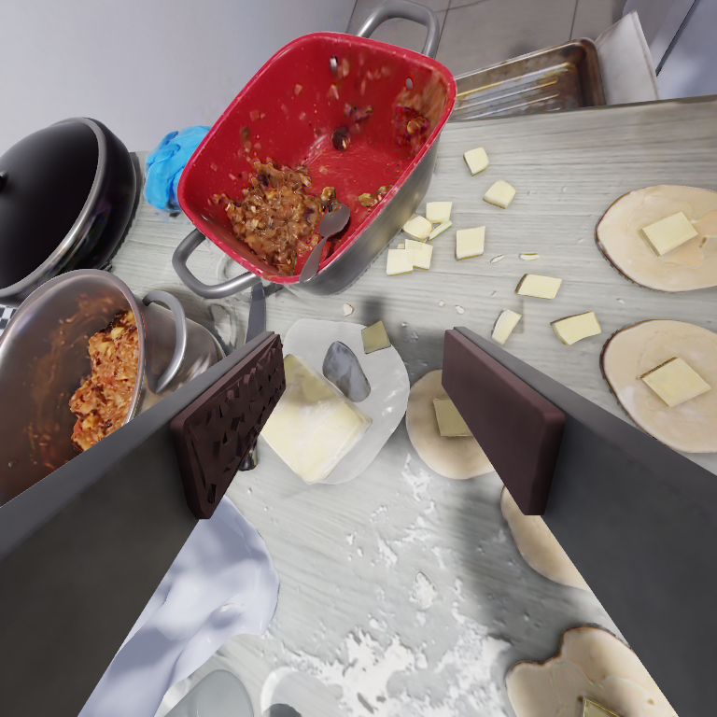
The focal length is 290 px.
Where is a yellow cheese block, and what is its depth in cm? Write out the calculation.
Pixel: (348, 402)
Opposite edges: (317, 482), (358, 323)
Size in the image = √((358 − 317)² + (482 − 323)²) = 164 px
Actual size ≈ 16.7 cm
Distance = focal length × actual size / size in the image = 290 × 16.7 / 164 = 29.5 cm
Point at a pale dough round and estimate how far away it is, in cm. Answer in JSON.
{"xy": [638, 342], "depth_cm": 24.1}
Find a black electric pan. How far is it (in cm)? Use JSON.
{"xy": [87, 254], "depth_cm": 45.6}
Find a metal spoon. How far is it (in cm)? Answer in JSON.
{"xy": [328, 221], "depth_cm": 36.1}
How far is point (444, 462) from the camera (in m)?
0.264
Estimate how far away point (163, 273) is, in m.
0.451
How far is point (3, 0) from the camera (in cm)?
66.2
